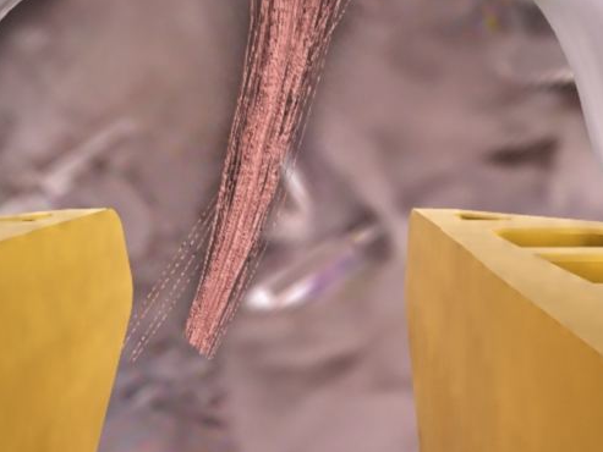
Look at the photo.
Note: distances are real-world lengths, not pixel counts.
Based on this photo, what's the distance between the point at (428, 95) and the point at (26, 180)?
=> ~11.2 cm
how far is it the point at (98, 70) to the point at (303, 324)
=> ~9.1 cm
distance from camera to the point at (26, 180)?
=> ~15.4 cm
does the point at (98, 70) sit closer to the lens than the point at (303, 324) does
=> yes
